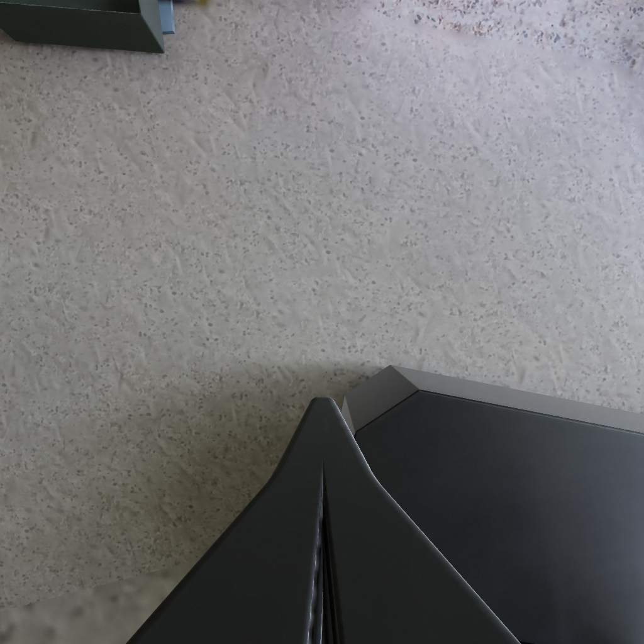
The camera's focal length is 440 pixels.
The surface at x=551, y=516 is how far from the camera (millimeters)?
approximately 498 millimeters
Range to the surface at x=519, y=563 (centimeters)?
approximately 50.0 centimeters
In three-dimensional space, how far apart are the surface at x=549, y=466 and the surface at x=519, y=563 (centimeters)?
approximately 11.6 centimeters
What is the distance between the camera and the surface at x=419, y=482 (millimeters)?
approximately 496 millimeters
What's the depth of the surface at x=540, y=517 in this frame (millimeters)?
approximately 498 millimeters
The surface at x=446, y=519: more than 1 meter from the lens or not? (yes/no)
no
